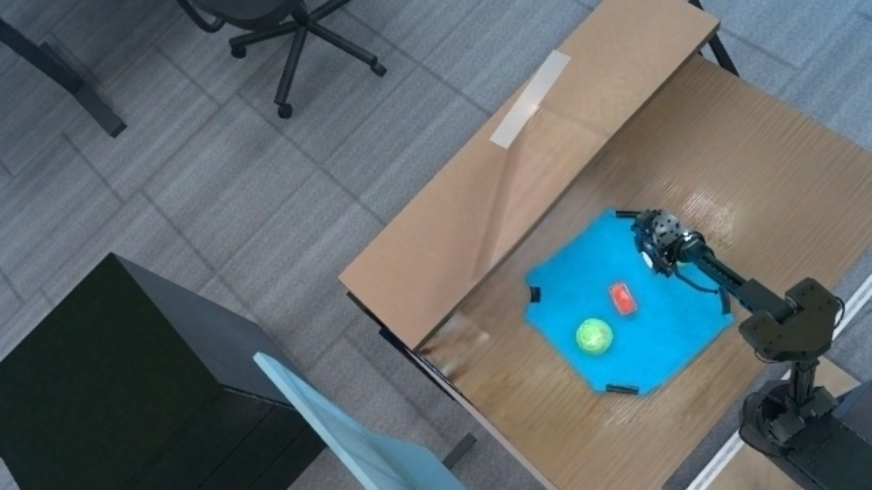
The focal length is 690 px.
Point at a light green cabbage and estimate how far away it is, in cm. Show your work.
Position in the image: (594, 338)
Opposite edges: (581, 323), (606, 348)
Size in pixels = sqrt((606 - 581)**2 + (348 - 323)**2) = 35 px
Actual size ~ 5.8 cm
Depth = focal length * actual size / size in pixels = 690 * 5.8 / 35 = 114.3 cm
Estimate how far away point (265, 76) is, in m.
2.559
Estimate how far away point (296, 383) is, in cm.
130.1
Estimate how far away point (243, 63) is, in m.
2.610
